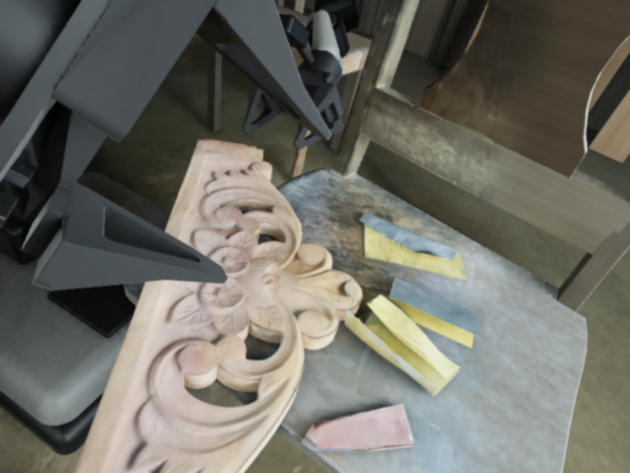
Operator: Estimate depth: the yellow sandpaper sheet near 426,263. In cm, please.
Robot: 57.3
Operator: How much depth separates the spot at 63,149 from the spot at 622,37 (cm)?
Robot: 25.3
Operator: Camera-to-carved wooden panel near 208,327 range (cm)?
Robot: 40.9
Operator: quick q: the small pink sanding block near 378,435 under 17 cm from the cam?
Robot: no
